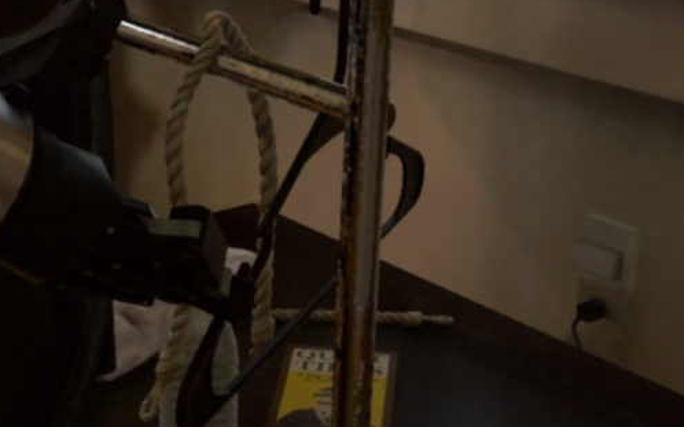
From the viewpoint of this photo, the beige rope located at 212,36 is 1.0 m away.
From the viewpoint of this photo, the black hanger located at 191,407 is 0.9 m away.
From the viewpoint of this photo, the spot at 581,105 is 2.1 m away.
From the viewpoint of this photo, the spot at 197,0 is 2.6 m away.
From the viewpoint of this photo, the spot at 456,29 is 2.2 m away.
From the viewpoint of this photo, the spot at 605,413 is 1.5 m away.
